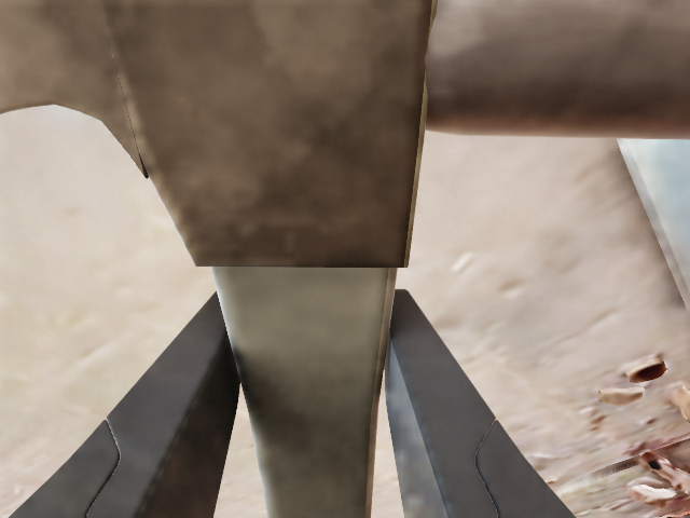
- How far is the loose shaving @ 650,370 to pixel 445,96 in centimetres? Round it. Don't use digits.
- Twenty centimetres.
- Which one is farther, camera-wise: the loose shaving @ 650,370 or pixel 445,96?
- The loose shaving @ 650,370.
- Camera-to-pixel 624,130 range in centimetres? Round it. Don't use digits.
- Seven centimetres.
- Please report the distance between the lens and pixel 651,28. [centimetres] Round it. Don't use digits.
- Six centimetres.
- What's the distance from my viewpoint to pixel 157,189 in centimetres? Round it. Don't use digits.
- Seven centimetres.
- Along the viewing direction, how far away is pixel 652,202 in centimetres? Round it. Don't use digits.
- Sixteen centimetres.
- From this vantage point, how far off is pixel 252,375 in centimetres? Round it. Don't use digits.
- Ten centimetres.
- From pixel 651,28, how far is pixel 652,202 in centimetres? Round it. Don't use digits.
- Twelve centimetres.
